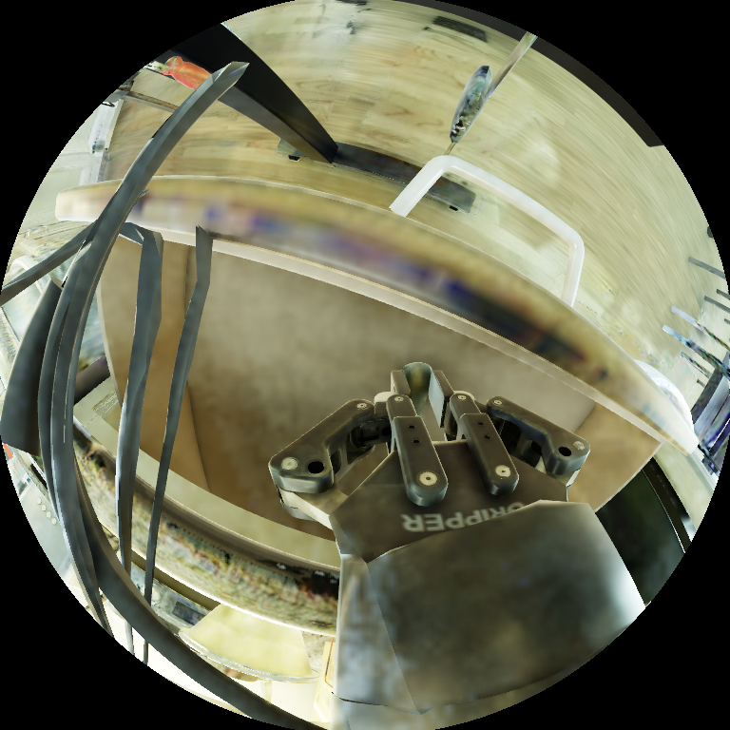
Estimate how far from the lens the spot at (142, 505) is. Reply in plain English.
In this image, the depth of the spot at (142, 505) is roughly 7.2 centimeters.
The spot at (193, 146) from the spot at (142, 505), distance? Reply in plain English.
The spot at (193, 146) and the spot at (142, 505) are 130.2 centimeters apart.
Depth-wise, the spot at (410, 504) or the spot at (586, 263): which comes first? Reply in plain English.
Of the spot at (410, 504) and the spot at (586, 263), the shallower in depth is the spot at (410, 504).
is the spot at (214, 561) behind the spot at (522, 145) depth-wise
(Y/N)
N
